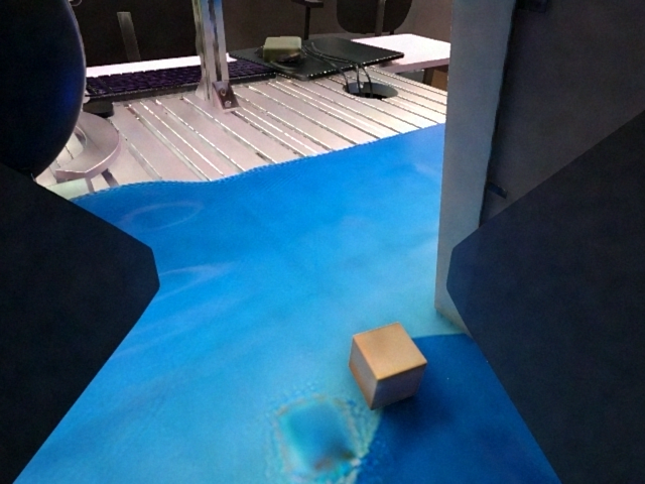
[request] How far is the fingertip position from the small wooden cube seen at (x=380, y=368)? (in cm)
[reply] ~12.1 cm.
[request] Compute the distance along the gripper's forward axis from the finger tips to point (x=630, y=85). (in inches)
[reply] ~1.3 in.
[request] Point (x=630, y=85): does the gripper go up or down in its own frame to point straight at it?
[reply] Up.
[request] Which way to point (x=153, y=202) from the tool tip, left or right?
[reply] Left.
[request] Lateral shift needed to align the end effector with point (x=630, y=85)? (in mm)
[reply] Right: 91 mm.
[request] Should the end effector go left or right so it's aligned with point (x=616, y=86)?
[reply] Right.
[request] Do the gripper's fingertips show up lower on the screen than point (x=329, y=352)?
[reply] No.
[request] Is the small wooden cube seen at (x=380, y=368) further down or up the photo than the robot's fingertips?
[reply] Down.
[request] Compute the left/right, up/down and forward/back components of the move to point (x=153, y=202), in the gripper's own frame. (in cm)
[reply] Left: 14.5 cm, down: 7.4 cm and forward: 24.2 cm.
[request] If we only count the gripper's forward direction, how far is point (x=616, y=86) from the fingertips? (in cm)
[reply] ~3.5 cm.
